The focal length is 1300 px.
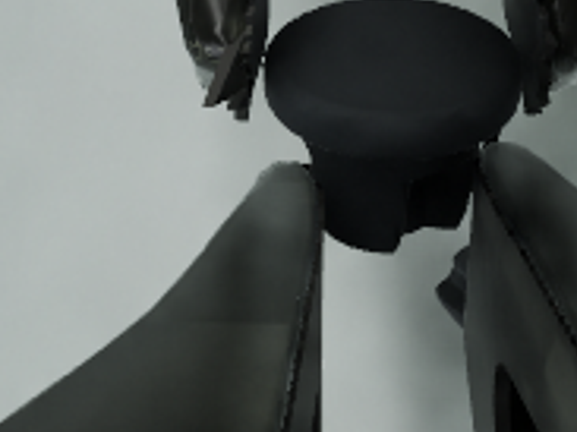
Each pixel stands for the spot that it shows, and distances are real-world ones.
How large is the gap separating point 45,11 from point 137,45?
1.8cm

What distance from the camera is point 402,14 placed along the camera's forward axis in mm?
99

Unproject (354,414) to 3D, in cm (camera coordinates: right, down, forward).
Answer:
(1.0, 3.1, 20.3)

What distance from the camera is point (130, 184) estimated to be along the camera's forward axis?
217 mm

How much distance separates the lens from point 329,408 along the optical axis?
203 mm

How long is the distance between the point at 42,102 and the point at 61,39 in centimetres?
1.2

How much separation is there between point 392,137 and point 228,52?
0.012 metres

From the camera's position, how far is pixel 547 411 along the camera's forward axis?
0.071 meters

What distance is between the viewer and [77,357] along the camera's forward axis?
0.210 m

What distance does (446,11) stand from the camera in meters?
0.099

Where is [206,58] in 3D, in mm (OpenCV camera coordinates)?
(-6, -11, 88)

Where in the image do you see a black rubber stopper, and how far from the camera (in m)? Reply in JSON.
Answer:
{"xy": [379, 93], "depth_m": 0.090}

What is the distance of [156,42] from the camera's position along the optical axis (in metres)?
0.223

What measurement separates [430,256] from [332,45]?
116 millimetres

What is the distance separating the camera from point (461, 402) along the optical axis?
20.1 cm
